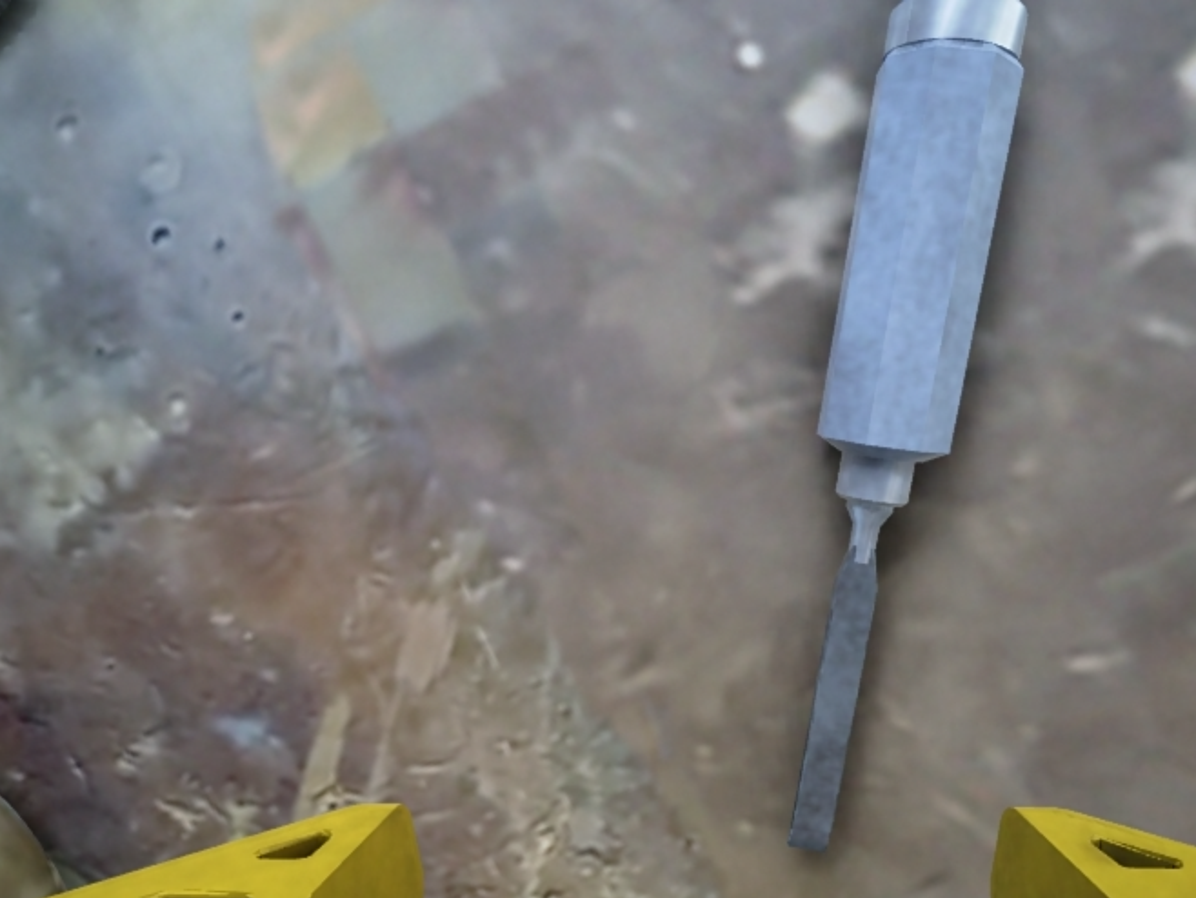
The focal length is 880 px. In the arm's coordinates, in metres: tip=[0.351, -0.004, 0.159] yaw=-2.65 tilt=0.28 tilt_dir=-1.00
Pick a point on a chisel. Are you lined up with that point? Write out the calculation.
Chisel: pixel (886, 333)
Spot straight below the gripper: (707, 562)
Offset right in the image ≈ 0.041 m
Offset up in the image ≈ 0.057 m
Image right, in the arm's axes = (cos(yaw), sin(yaw)) = (cos(-2.65), sin(-2.65)) = (-0.882, -0.472)
Image up, in the arm's axes = (-sin(yaw), cos(yaw)) = (0.472, -0.882)
Move = offset right * image right + offset up * image up = 0.041 * (-0.882, -0.472) + 0.057 * (0.472, -0.882) = (-0.009, -0.070) m
Target = tip + move = (0.351, -0.004) + (-0.009, -0.070) = (0.342, -0.074) m
Distance to move = sqrt((-0.009)^2 + (-0.070)^2) = 0.071 m
Lined up (within 0.02 m)? 0.071 >= 0.02, so no
